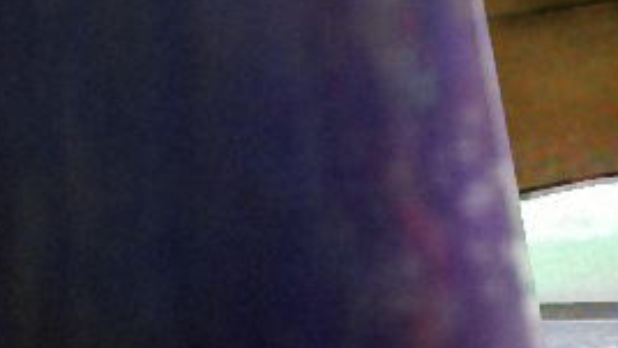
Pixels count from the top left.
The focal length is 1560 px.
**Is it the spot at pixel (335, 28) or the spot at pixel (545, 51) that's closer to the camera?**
The spot at pixel (335, 28).

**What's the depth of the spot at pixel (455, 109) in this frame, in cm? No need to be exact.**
~9 cm.

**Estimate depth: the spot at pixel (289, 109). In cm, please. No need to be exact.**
~8 cm.

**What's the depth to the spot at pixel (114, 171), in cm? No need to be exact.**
~7 cm.

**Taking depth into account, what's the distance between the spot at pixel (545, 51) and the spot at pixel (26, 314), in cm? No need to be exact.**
~37 cm.

